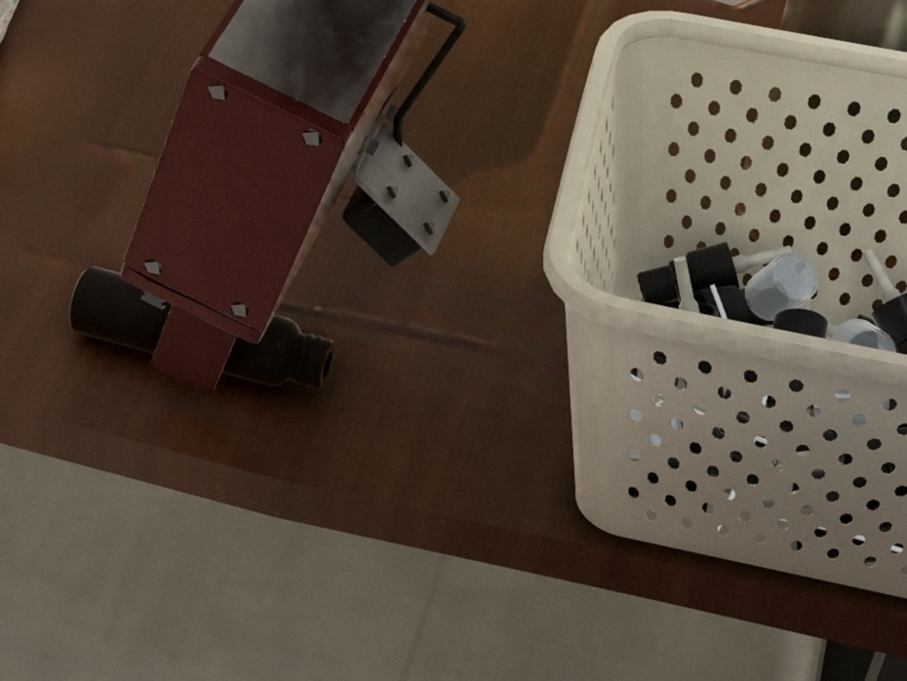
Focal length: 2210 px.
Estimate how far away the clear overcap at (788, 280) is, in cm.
74.6
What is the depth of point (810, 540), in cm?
67.2
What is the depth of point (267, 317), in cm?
60.8
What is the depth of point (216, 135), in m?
0.571
